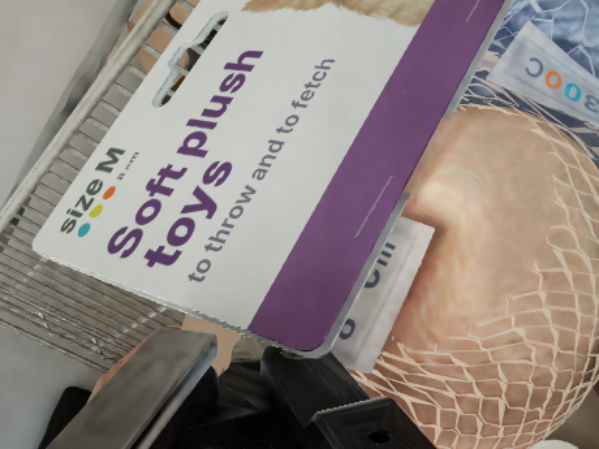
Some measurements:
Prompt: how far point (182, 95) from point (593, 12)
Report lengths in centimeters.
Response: Best guess: 8.2 cm.

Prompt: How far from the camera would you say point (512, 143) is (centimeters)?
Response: Close to 11.9 cm.

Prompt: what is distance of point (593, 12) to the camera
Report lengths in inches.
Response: 5.3 in or so.

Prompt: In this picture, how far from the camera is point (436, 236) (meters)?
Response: That's 0.122 m.

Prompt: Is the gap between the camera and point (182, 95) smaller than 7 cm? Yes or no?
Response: no

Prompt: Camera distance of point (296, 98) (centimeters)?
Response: About 14.3 cm.

